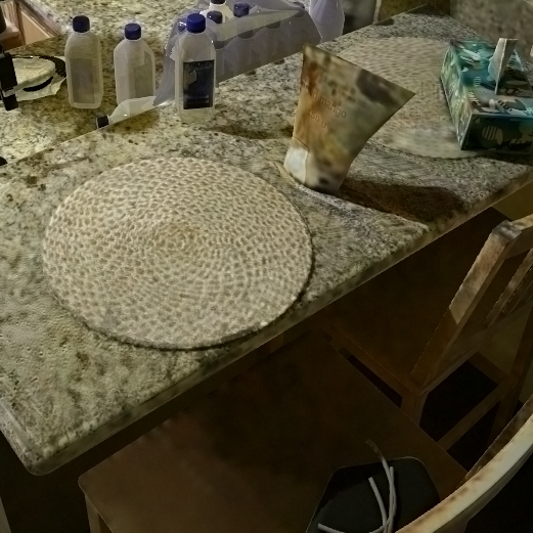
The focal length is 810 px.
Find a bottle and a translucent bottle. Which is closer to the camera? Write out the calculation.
Bottle: at (195, 107), depth ≈ 134.4 cm
Translucent bottle: at (86, 68), depth ≈ 149.4 cm
Compare the depths: 134.4 < 149.4
Closer to the camera: bottle
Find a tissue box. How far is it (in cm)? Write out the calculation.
Location: (485, 108)
Endpoints: (449, 108), (530, 86)
Size in the image = √((530 - 449)² + (108 - 86)²) = 84 px
Actual size ≈ 14.1 cm
Depth = focal length × actual size / size in the image = 810 × 14.1 / 84 = 136.0 cm
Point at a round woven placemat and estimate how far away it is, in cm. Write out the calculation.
Location: (245, 242)
Endpoints: (40, 253), (312, 253)
Size in the image = 312 - 40 = 272 px
Actual size ≈ 38.0 cm
Depth = focal length × actual size / size in the image = 810 × 38.0 / 272 = 113.2 cm
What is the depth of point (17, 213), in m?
1.178
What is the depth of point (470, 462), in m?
2.029
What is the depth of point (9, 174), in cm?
123.8
